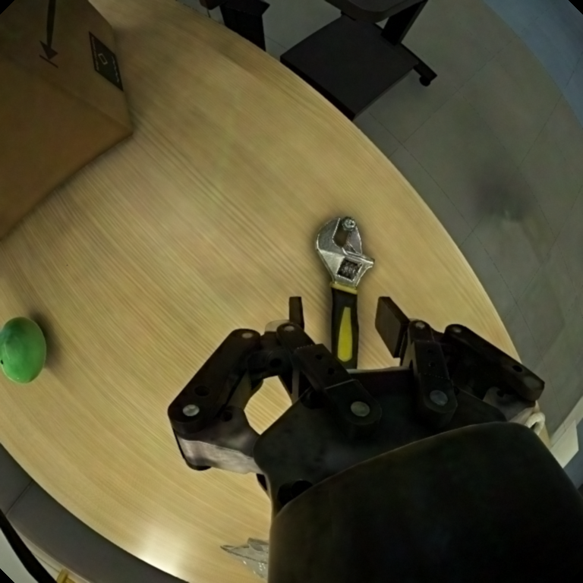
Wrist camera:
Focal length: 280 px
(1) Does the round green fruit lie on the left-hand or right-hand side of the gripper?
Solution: left
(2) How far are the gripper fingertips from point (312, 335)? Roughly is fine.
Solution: 11cm
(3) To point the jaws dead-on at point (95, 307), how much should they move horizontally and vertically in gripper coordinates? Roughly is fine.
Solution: left by 25cm, down by 4cm
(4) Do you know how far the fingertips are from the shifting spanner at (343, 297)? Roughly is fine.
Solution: 8cm
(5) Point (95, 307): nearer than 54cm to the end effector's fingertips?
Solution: yes
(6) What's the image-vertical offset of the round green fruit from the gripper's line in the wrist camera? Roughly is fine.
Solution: down by 8cm
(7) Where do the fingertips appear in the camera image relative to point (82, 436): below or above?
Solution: above
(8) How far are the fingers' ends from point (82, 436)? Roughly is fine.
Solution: 43cm
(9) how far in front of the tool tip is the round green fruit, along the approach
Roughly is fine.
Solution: 2cm
